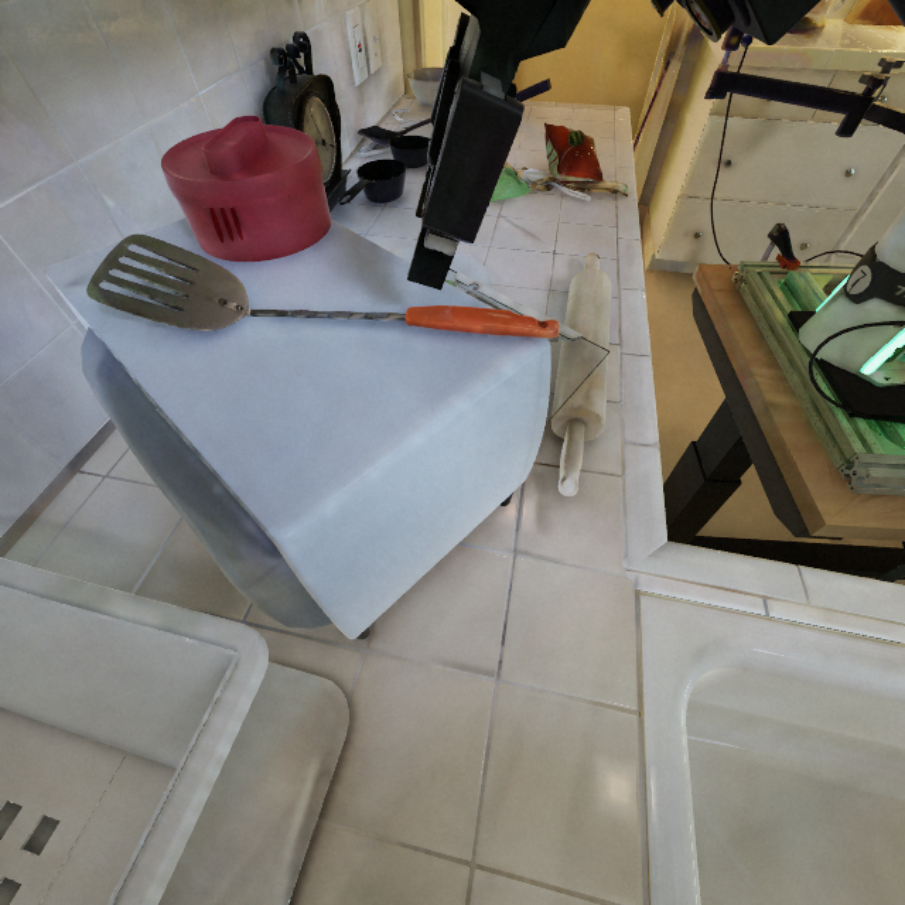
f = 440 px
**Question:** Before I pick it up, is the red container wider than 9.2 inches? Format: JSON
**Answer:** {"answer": false}

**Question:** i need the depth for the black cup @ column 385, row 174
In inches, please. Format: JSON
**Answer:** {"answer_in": 35.3}

